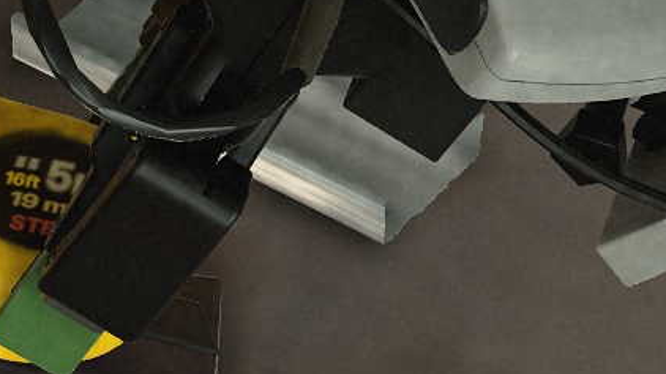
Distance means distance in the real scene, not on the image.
need distance the spot at pixel (84,259) to the spot at pixel (630,245)
Answer: 0.126 m
Is the spot at pixel (333,87) farther from the camera than the spot at pixel (579,133), or is it the other way around?
Answer: the spot at pixel (333,87)
How far off is the spot at pixel (152,210) from whoever took this picture?
Answer: 1.011 m
Find the depth of the spot at pixel (224,79).
Answer: 1.027 m
Is the spot at pixel (630,245) out past 2 m from the camera?
Answer: no
how far apart the spot at pixel (579,133) and the spot at pixel (224,79)
Answer: 0.084 m
Need depth of the spot at pixel (570,123) from the camera.
Answer: 1.012 m
depth of the spot at pixel (84,259)
Answer: 1.029 m
